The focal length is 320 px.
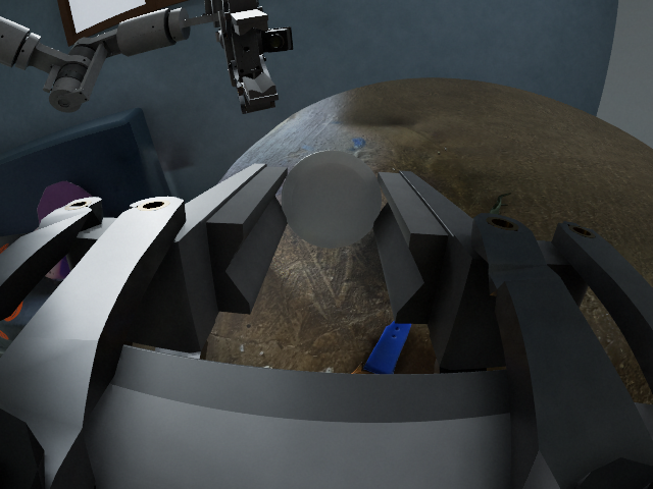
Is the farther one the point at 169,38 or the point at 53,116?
the point at 53,116

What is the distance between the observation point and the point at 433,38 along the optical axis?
1.00 metres

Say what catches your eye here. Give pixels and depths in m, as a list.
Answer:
- shallow round disc (332, 181): 0.108 m

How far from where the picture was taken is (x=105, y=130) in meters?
0.99

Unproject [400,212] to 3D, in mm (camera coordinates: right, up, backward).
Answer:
(16, 7, -69)

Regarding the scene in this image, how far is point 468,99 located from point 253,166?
681 mm

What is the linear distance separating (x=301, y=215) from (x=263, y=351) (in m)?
0.14

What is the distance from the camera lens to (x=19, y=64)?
11.78 inches

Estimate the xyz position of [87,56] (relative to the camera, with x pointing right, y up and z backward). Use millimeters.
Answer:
(-423, 333, -389)

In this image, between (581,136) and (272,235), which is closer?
(272,235)

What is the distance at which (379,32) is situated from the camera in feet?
3.29

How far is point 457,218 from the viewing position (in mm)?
64

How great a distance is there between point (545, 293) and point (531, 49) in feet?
4.93

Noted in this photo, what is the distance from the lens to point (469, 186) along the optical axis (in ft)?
1.18

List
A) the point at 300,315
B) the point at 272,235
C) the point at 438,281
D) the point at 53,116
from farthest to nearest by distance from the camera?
the point at 53,116, the point at 300,315, the point at 272,235, the point at 438,281

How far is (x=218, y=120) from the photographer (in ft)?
4.10

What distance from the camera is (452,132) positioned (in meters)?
0.48

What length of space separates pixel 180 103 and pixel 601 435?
1465 millimetres
